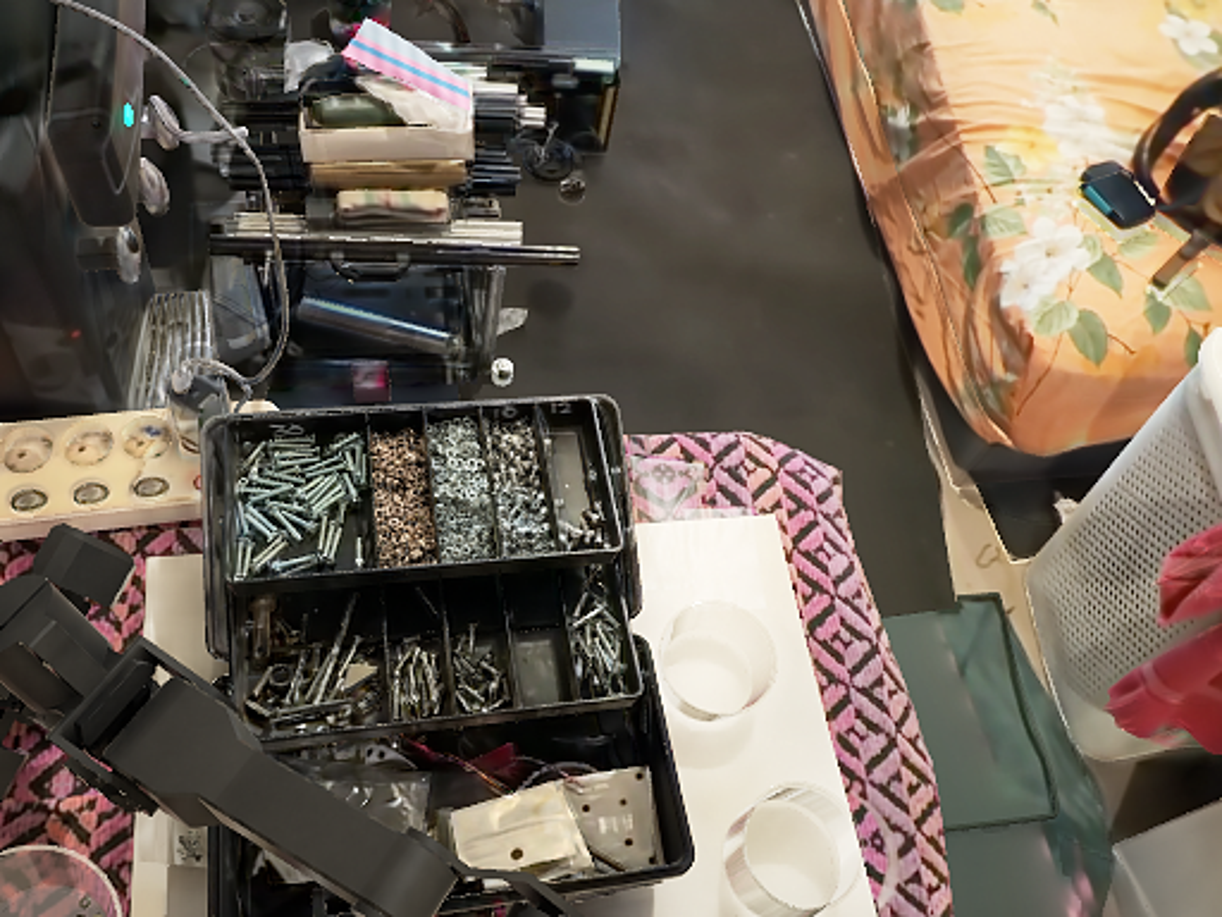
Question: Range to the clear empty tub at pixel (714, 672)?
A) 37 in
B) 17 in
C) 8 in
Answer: A) 37 in

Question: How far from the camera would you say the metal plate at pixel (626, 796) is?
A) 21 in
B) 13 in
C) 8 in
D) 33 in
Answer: D) 33 in

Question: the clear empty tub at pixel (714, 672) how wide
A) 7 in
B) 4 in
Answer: B) 4 in

